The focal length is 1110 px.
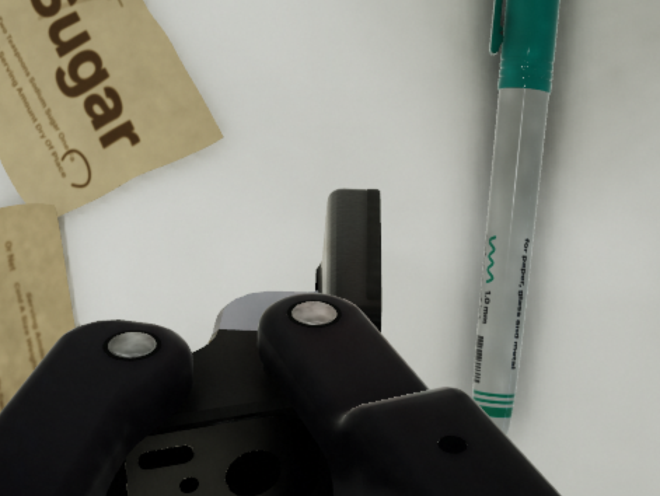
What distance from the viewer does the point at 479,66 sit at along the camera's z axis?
0.268 m

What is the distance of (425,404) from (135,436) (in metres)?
0.028

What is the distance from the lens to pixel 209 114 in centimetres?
26.5

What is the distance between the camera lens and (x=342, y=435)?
9.8 cm

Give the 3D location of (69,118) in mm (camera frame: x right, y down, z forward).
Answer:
(-61, -30, 263)

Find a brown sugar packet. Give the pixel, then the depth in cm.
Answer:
[24, 35], 26.4 cm

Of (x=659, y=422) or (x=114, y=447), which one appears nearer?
(x=114, y=447)

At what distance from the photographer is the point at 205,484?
0.376 feet

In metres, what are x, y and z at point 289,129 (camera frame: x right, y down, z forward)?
(-0.010, -0.028, 0.268)

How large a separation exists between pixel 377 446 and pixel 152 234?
18.3 cm

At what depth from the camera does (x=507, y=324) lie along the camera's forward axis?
0.257 metres

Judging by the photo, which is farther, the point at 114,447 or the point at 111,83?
the point at 111,83

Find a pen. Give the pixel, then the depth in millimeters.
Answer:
(510, 220), 256 millimeters

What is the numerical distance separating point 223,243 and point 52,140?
0.046m

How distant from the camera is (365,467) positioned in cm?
9.4

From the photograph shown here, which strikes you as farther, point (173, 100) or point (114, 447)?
point (173, 100)

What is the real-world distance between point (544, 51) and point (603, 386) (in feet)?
0.269

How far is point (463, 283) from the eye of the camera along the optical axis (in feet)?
0.880

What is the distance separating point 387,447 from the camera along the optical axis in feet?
0.298
